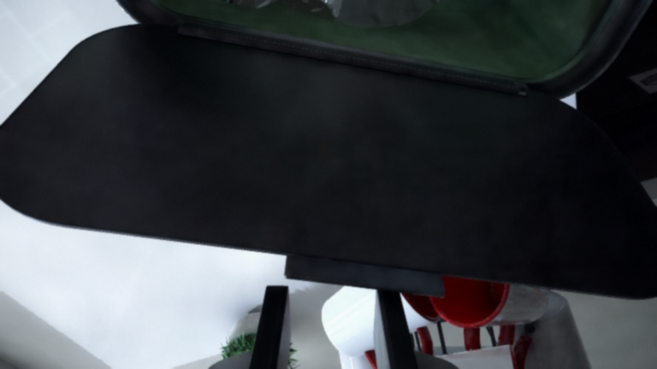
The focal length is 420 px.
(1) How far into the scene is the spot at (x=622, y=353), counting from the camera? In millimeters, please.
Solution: 770
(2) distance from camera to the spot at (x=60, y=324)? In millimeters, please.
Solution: 725
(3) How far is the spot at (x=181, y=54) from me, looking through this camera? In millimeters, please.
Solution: 177
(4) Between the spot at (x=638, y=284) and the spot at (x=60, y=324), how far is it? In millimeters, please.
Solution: 844
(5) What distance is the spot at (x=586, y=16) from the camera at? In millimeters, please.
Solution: 217
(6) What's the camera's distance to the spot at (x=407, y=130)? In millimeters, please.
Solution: 169
